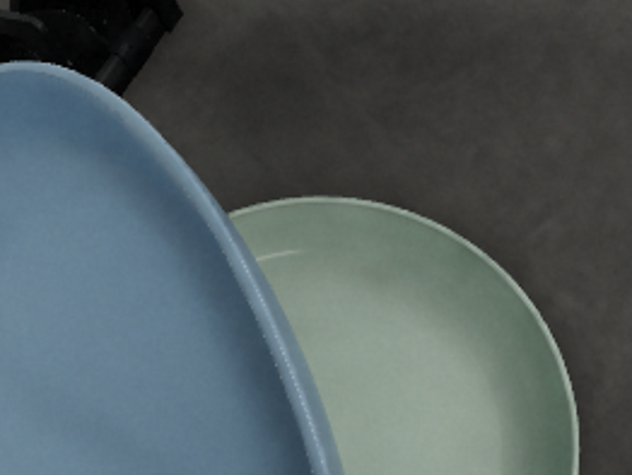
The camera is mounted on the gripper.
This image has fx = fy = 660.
Input: What is the depth value of the blue plate near x=131, y=454?
Output: Around 5.4 inches
Input: How far away from the viewer does the spot at pixel x=114, y=336 sit?
Output: Around 5.5 inches
Input: what depth is the spot at pixel x=510, y=261 at
Output: Around 10.6 inches
Input: The spot at pixel x=377, y=198 is how far from the camera?
Output: Around 11.6 inches
Input: Tell me how far it is between the blue plate near x=131, y=454 and the spot at pixel x=488, y=408.
Output: Around 5.9 inches
